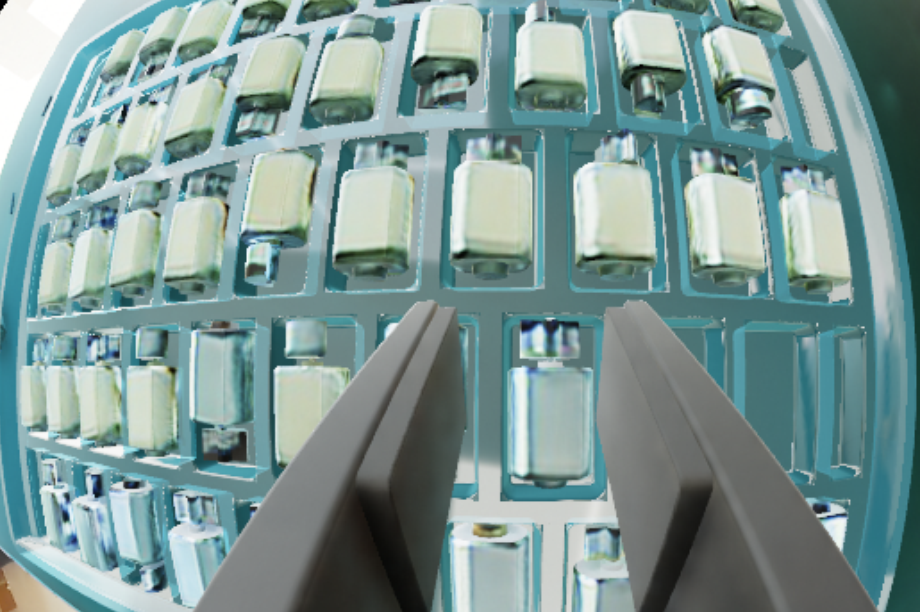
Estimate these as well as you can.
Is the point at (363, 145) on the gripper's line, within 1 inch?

nope

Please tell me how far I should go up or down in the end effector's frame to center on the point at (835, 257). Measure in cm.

1.6 centimetres up

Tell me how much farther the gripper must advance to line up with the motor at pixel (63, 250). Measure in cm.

4.4 centimetres

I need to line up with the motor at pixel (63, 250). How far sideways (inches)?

7.3 inches left

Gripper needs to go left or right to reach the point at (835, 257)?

right

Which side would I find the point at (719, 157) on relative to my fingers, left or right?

right

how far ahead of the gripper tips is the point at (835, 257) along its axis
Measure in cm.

3.4 centimetres

